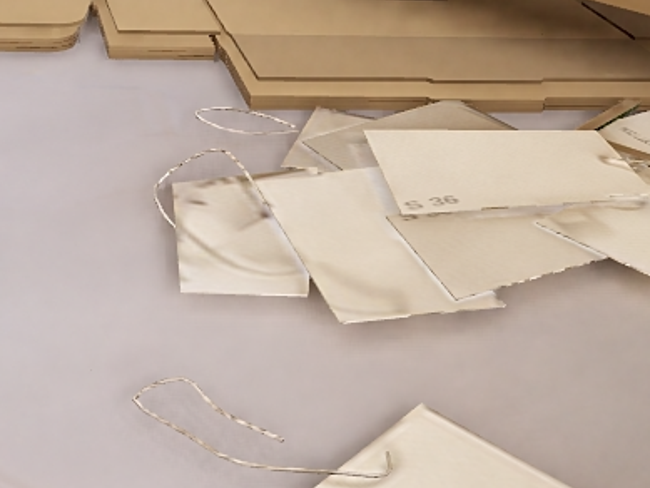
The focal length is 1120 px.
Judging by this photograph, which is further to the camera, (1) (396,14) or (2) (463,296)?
(1) (396,14)

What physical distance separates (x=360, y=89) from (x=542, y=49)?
111 millimetres

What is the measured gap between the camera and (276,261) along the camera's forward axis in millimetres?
324

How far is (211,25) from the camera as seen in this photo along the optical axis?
1.598ft

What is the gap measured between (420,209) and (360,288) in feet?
0.158

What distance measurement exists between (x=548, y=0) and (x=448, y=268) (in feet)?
0.989

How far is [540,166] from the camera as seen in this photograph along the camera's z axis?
1.278 ft

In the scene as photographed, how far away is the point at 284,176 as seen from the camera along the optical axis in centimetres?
37.3

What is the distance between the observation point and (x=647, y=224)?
36.5 centimetres

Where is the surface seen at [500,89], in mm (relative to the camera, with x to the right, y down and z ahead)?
(73, -64, 466)

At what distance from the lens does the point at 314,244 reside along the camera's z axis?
1.082ft

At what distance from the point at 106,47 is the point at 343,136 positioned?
12.5cm

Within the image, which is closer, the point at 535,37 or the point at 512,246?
the point at 512,246

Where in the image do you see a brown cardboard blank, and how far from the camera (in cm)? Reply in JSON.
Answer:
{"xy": [518, 91], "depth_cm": 46.7}

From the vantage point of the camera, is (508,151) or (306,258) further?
(508,151)

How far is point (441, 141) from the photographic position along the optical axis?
0.398 meters

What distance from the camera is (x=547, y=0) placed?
0.584 m

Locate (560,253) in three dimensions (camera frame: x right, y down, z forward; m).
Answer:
(0.071, 0.003, 0.344)
